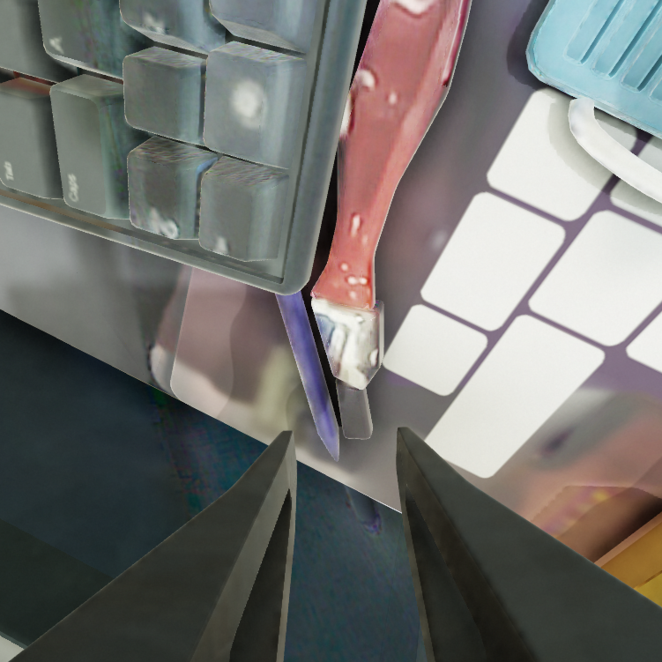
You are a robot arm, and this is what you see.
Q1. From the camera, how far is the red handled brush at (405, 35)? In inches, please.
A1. Estimated at 3.7 in.

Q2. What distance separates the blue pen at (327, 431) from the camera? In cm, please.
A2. The camera is 16.1 cm from the blue pen at (327, 431).

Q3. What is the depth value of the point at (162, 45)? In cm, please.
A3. Maybe 9.7 cm.

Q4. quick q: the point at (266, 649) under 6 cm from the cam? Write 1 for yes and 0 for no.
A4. 0

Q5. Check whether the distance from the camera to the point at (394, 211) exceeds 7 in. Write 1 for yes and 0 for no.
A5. 0

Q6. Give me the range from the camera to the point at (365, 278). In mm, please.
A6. Its depth is about 124 mm.

